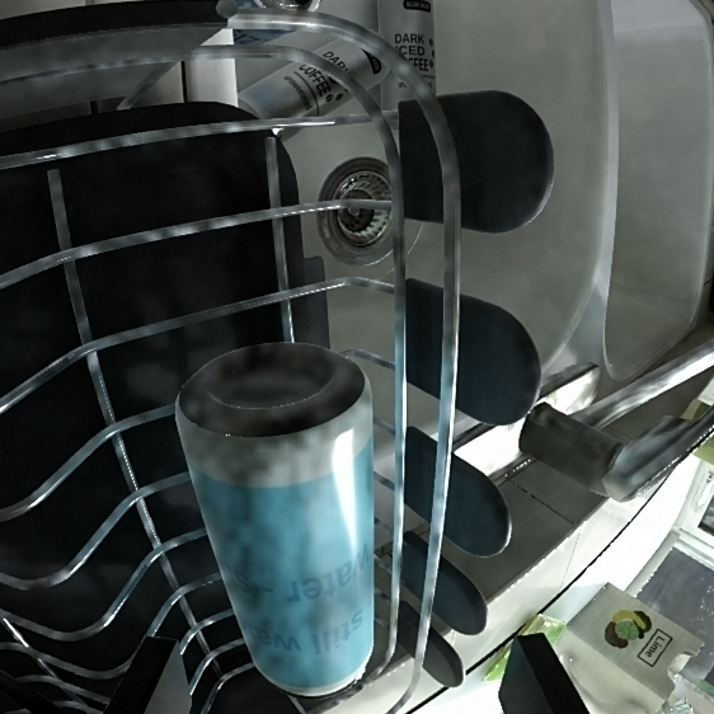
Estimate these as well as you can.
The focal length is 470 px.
Q: how far away is the dish rack at (1, 71) from the camera in this shot
Give it in millimetres. Say it as you would aloud.
A: fifty-seven millimetres
Q: How far do you reckon the surface at (595, 62) is from the dish rack at (1, 71) in millimetres? Say it as you would aloud.
A: four hundred thirty-three millimetres
Q: is the surface at (309, 161) closer than 900 millimetres to the camera
A: yes
Q: I want to know how far the surface at (497, 685) is from the surface at (541, 145). Give it in millimetres. Say it as you would aloud.
A: five hundred fifty-six millimetres
Q: From this vantage point, how far off is the surface at (541, 145) in millimetres? Say it as you would aloud.
A: ninety-seven millimetres
Q: in the picture how much farther away the surface at (708, 13) is than the surface at (595, 62)
Give it in millimetres. Say it as you would aloud.
A: one hundred forty-three millimetres
Q: farther from camera: the surface at (224, 192) than the surface at (497, 685)?
A: no
Q: Estimate the distance between the camera and the surface at (616, 350). Give it in millimetres. Say it as you would aloud.
A: five hundred sixty-nine millimetres
